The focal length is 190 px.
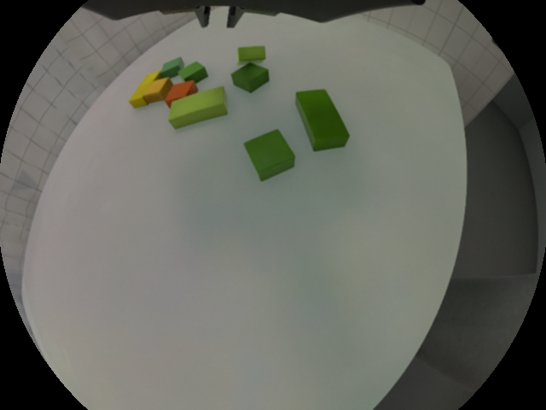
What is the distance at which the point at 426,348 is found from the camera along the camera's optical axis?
16.6 cm

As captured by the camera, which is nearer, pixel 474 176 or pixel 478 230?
pixel 478 230

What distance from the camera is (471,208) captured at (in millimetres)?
809

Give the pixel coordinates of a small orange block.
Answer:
(178,89)

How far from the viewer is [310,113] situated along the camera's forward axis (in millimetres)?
139

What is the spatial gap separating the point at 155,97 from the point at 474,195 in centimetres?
176.1

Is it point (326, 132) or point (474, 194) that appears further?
point (474, 194)

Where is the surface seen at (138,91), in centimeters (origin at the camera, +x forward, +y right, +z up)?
(17.4, -17.6, 14.8)

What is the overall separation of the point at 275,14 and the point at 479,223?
1.64 meters

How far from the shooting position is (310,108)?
0.460 ft

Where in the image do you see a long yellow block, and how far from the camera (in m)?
[135,102], 0.174 m

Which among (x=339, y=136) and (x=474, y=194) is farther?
(x=474, y=194)

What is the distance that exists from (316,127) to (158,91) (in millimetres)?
186

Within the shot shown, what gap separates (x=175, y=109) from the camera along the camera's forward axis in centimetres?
15.3

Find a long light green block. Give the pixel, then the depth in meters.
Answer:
[217, 101], 0.150 meters

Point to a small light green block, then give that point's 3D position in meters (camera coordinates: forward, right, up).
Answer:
(256, 55), at (0.156, -0.017, 0.157)

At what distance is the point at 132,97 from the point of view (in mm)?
172

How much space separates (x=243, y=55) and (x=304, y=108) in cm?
9.5

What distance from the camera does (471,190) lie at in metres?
0.84

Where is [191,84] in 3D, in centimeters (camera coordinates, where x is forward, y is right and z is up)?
(16.4, -8.8, 13.0)

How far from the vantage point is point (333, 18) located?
6.8 cm
